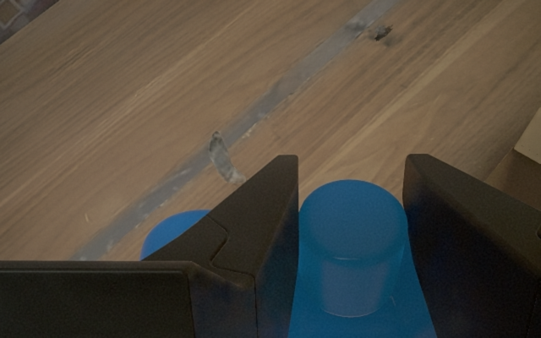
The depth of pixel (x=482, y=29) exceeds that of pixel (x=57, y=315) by 405 millimetres.
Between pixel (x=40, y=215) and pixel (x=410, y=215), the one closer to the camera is pixel (x=410, y=215).
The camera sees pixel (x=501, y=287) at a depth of 68 millimetres.
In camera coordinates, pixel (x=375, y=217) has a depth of 106 millimetres.
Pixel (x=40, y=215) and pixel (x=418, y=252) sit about 422 millimetres from each other.
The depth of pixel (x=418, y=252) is 99 millimetres.
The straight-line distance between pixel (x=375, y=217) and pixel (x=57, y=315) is 76 millimetres.
